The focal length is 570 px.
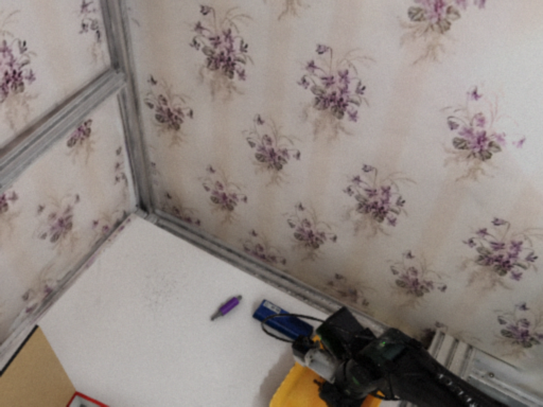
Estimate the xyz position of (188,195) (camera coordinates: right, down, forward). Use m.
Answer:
(-0.192, -0.018, 1.309)

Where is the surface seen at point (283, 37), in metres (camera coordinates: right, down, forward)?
(0.019, -0.258, 0.882)

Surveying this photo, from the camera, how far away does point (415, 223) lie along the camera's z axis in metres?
1.022

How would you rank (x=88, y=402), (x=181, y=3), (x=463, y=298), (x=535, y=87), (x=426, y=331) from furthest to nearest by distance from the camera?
(x=426, y=331)
(x=463, y=298)
(x=88, y=402)
(x=181, y=3)
(x=535, y=87)

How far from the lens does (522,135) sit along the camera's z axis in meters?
0.795

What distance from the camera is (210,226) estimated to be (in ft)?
4.428

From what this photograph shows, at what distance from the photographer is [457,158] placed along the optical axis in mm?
879

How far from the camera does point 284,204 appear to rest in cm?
117.0

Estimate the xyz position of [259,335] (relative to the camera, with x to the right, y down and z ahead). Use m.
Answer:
(-0.025, 0.270, 1.157)

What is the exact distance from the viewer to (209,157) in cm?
117.8

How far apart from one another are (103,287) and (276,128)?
513 mm

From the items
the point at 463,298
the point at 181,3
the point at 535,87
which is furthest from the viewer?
the point at 463,298

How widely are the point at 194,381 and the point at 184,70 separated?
58.7 cm

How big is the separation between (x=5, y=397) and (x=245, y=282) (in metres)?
0.556

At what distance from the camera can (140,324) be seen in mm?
1156

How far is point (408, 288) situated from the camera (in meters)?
1.156

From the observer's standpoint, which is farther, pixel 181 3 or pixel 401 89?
pixel 181 3

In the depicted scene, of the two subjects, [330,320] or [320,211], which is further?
[320,211]

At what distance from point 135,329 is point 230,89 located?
520mm

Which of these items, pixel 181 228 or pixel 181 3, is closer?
pixel 181 3

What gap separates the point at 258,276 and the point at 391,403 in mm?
389

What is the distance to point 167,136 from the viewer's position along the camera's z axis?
1191 mm

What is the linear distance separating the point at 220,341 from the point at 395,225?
42.0 cm
